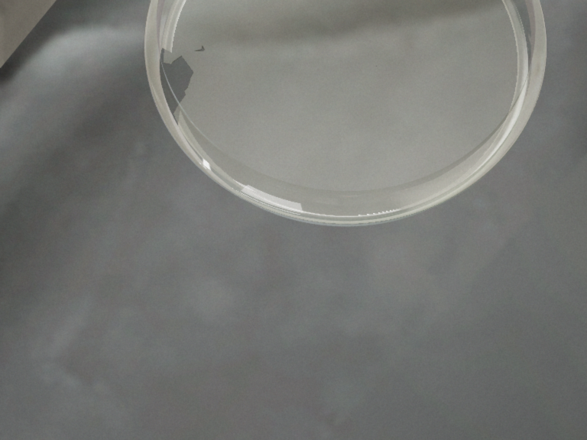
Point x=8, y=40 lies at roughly eleven centimetres from the camera.
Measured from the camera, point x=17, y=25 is eleven centimetres away.
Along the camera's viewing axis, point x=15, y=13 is eleven centimetres out.
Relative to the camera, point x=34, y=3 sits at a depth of eleven centimetres.
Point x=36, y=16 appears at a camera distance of eleven centimetres.
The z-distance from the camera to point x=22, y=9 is eleven centimetres.
